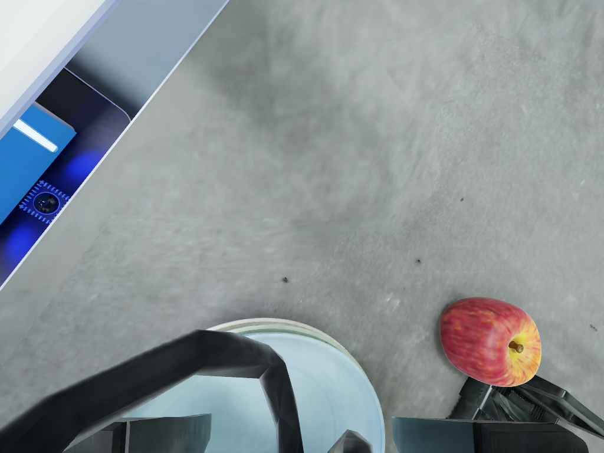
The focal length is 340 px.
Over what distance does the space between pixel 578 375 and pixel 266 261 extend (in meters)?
0.388

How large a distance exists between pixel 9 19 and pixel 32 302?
0.167 m

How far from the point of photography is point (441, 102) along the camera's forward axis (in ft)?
0.981

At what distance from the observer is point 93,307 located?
0.223m

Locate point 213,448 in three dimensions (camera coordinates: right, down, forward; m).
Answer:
(-0.058, 0.147, 0.225)

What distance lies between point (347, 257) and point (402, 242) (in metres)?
0.054

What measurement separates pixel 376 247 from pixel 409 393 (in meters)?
0.141

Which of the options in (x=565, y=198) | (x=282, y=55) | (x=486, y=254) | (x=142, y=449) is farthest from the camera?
(x=565, y=198)

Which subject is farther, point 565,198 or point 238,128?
point 565,198

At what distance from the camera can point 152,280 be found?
234mm

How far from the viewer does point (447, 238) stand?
31.2 cm

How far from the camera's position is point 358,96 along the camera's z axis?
27.3 centimetres

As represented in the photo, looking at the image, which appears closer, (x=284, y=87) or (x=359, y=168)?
(x=284, y=87)

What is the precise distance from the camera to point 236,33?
9.43 inches

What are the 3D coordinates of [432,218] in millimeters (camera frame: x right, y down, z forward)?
(116, -7, 305)

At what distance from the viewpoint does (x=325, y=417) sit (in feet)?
0.836

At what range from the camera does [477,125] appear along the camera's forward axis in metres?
0.313
